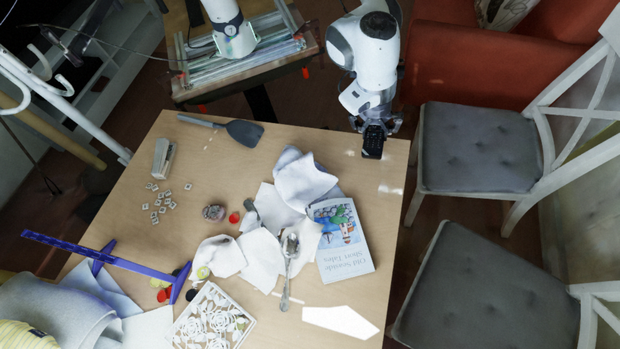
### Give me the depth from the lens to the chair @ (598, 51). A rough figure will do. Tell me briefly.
From the lens, the chair @ (598, 51) is about 89 cm away.

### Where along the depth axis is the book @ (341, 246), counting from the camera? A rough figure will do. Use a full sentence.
As far as I can tell, the book @ (341, 246) is 74 cm from the camera.

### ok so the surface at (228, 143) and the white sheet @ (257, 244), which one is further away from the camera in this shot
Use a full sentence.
Checking the surface at (228, 143) against the white sheet @ (257, 244), the farther from the camera turns out to be the surface at (228, 143).

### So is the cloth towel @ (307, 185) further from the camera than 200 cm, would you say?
no

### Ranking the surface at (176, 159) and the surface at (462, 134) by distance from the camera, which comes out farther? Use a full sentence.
Of the pair the surface at (176, 159) and the surface at (462, 134), the one farther out is the surface at (462, 134).

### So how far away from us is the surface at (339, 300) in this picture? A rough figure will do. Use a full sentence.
From where the picture was taken, the surface at (339, 300) is about 70 cm away.

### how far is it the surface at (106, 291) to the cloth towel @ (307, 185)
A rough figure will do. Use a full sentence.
As the crow flies, the surface at (106, 291) to the cloth towel @ (307, 185) is 60 cm.

